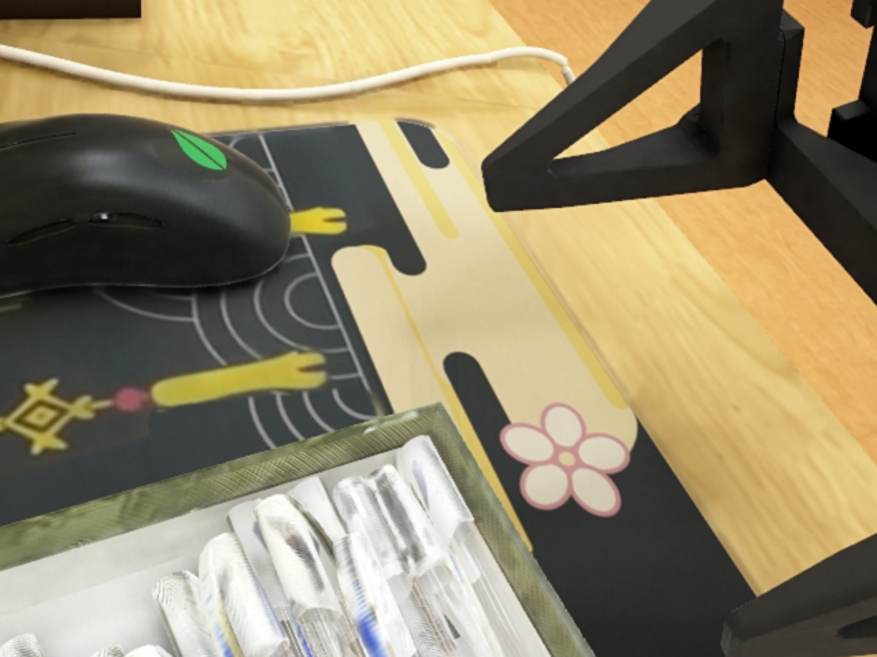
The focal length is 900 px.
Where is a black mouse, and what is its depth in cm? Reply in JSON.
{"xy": [14, 241], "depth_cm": 26.2}
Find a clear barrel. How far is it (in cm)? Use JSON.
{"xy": [395, 643], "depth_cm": 18.8}
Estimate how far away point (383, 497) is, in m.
0.219
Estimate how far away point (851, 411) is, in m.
1.459
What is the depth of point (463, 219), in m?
0.349
